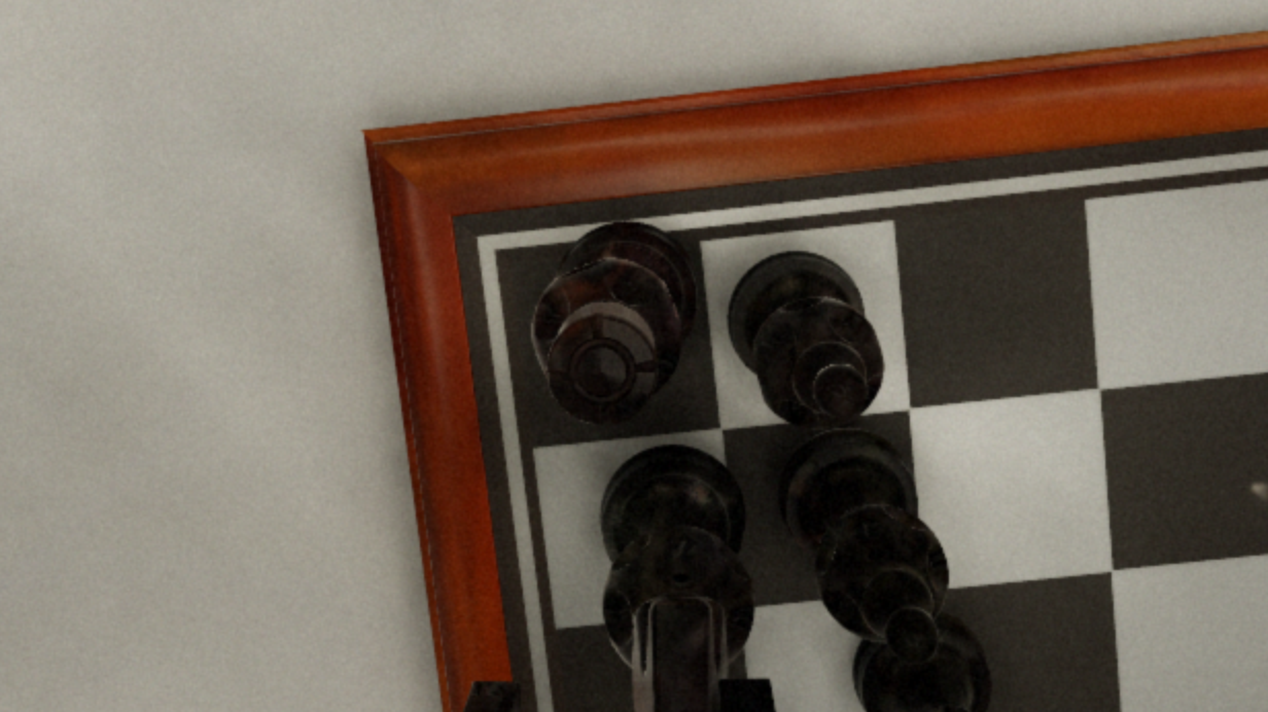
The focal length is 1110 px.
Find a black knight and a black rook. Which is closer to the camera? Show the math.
Black knight: pixel (659, 620), depth ≈ 14.9 cm
Black rook: pixel (630, 301), depth ≈ 17.8 cm
Depths: 14.9 < 17.8
Closer to the camera: black knight
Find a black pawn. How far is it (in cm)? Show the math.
Position in the image: (890, 577)
Edge pixels: (815, 570), (928, 525)
Size in the image = √((928 − 815)² + (570 − 525)²) = 122 px
Real size ≈ 2.1 cm
Distance from the camera = focal length × real size ÷ size in the image = 1110 × 2.1 ÷ 122 = 19.1 cm
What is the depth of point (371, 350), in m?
0.247
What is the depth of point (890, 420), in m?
0.229
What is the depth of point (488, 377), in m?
0.229
